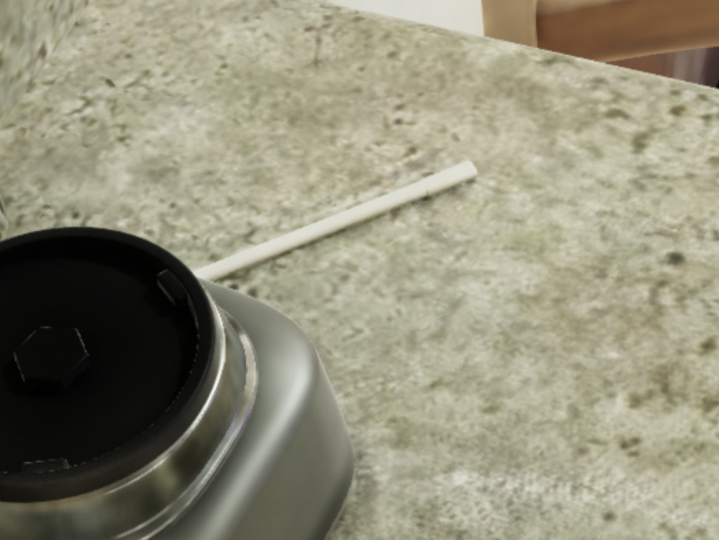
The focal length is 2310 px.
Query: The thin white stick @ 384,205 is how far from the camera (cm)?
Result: It's about 101.7cm away.
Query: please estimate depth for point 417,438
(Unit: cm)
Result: Close to 93.8cm.
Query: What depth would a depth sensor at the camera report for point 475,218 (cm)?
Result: 101.3cm.
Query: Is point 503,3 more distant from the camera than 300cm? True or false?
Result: false
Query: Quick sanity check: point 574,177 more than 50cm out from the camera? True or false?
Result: true
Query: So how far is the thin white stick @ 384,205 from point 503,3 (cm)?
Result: Looks like 43.2cm.
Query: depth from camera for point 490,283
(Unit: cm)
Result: Close to 98.7cm.
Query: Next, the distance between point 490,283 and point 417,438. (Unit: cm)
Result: About 8.6cm apart.
